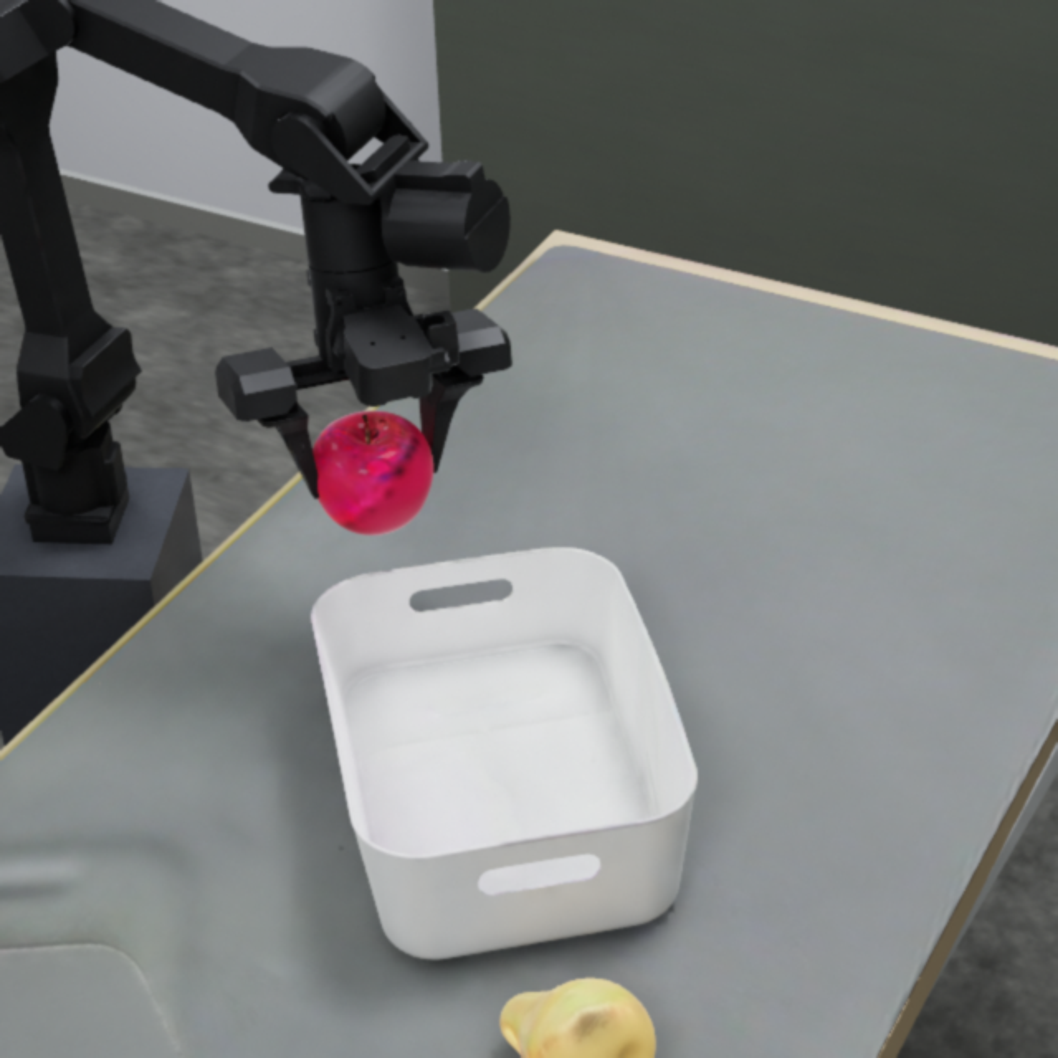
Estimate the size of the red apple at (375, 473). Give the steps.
Physical size ≈ 8.2 cm
Opposite edges: (367, 411), (383, 533)
Size in pixels = √((383 - 367)² + (533 - 411)²) = 123 px
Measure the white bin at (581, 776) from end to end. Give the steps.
Physical size ≈ 21.9 cm
Opposite edges: (344, 780), (679, 714)
Size in pixels = √((679 - 344)² + (780 - 714)²) = 341 px
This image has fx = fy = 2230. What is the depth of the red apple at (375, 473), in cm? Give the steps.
Depth = focal length · physical size / size in pixels = 2230 · 8.2 / 123 = 148.7 cm
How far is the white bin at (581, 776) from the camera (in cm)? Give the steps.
Depth = focal length · physical size / size in pixels = 2230 · 21.9 / 341 = 143.2 cm
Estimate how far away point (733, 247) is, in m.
2.987
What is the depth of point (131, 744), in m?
1.499
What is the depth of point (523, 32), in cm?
295.3
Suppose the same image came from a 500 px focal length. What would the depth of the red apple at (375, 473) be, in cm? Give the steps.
Depth = focal length · physical size / size in pixels = 500 · 8.2 / 123 = 33.3 cm
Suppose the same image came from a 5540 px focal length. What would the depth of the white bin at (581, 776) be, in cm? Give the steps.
Depth = focal length · physical size / size in pixels = 5540 · 21.9 / 341 = 355.8 cm
